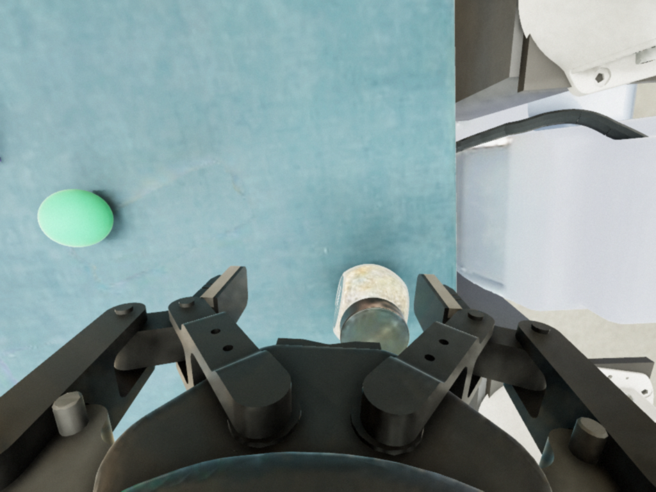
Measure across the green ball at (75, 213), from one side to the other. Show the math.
Physical size ≈ 6.2 cm
Edges: (75, 189), (75, 247)
Size in the image = 247 - 189 = 58 px
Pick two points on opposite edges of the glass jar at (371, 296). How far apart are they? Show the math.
Physical size ≈ 8.2 cm
Edges: (335, 306), (407, 288)
Size in the image = √((407 - 335)² + (306 - 288)²) = 74 px
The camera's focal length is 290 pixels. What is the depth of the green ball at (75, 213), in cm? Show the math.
Distance = focal length · physical size / size in the image = 290 · 6.2 / 58 = 31.0 cm
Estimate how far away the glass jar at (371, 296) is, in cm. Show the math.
Distance = focal length · physical size / size in the image = 290 · 8.2 / 74 = 32.1 cm
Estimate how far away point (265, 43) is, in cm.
30.0
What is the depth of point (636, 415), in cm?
6.4
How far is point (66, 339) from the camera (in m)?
0.409
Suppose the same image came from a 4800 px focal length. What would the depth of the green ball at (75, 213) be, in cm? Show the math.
Distance = focal length · physical size / size in the image = 4800 · 6.2 / 58 = 513.1 cm
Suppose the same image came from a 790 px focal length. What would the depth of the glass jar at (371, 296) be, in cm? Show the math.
Distance = focal length · physical size / size in the image = 790 · 8.2 / 74 = 87.5 cm
